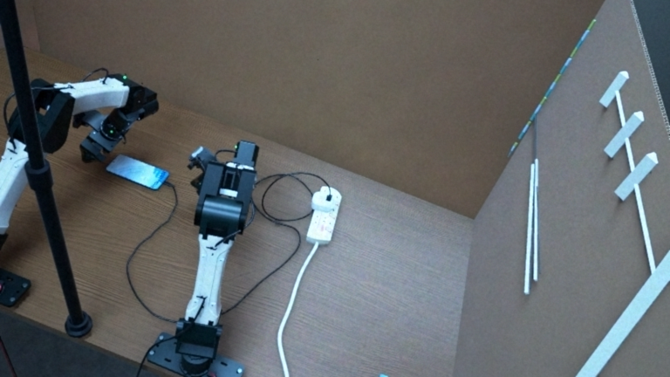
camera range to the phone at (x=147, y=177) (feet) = 4.9
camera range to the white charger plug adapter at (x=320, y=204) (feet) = 5.0
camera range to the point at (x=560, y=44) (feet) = 4.2
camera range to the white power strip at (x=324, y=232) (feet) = 4.9
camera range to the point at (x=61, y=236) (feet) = 3.0
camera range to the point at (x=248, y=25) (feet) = 4.9
